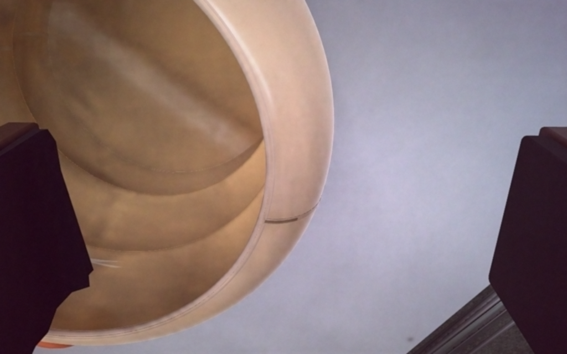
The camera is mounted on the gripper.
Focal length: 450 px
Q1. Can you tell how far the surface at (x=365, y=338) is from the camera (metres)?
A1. 0.221

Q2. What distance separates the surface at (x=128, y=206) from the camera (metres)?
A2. 0.152

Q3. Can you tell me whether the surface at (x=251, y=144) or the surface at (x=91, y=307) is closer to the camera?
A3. surface at (x=91, y=307)

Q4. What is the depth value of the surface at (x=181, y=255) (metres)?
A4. 0.122

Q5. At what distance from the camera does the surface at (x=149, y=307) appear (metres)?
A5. 0.115

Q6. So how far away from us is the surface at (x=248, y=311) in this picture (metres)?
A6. 0.215

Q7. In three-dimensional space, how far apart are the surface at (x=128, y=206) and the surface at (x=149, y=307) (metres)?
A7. 0.048

